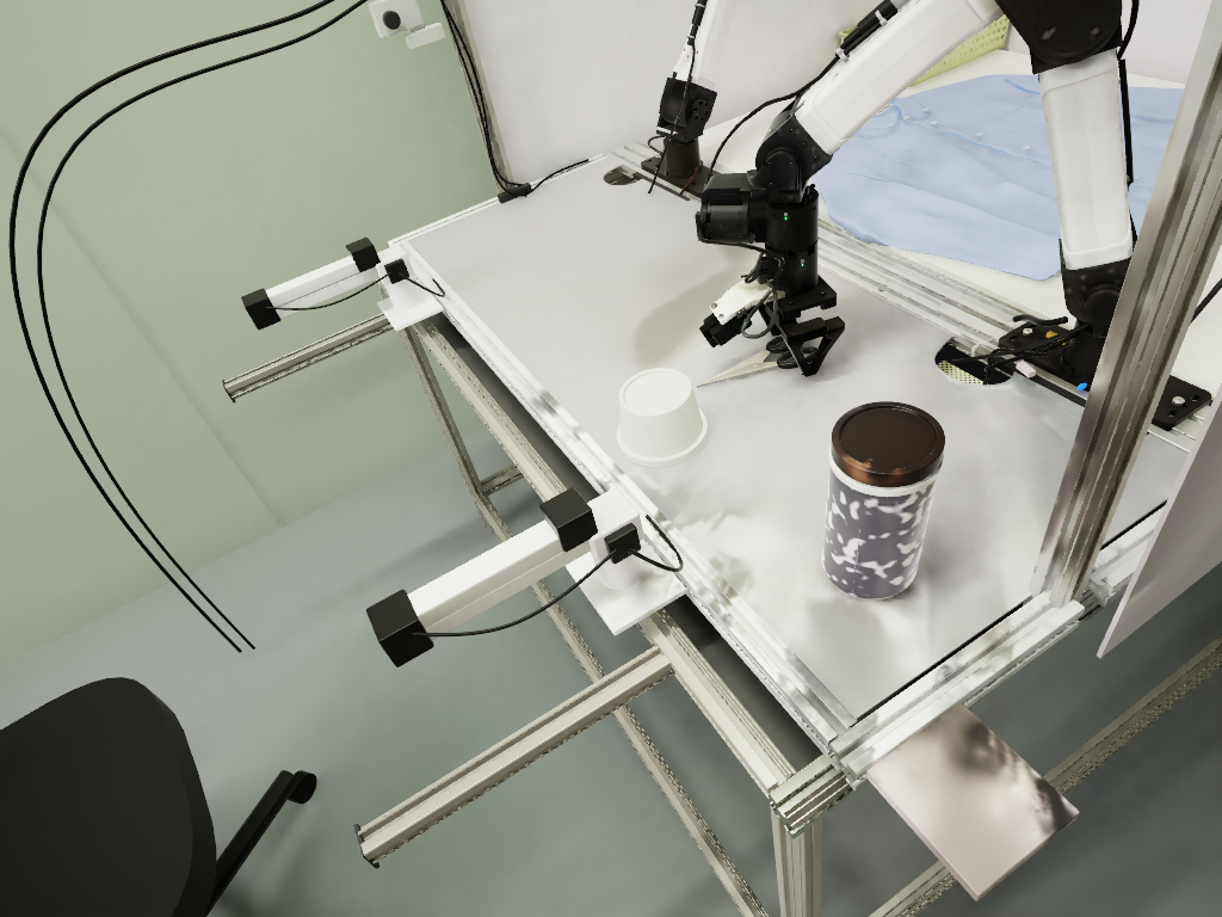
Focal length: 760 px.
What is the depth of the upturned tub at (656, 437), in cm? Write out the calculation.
True size ≈ 11.3 cm
Edges: (662, 367), (662, 466)
Apparent size = 466 − 367 = 99 px
Distance from the camera = focal length × true size ÷ apparent size = 760 × 11.3 ÷ 99 = 86.7 cm
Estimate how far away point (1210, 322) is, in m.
0.862
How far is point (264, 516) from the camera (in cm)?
200.5
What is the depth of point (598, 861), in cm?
128.6
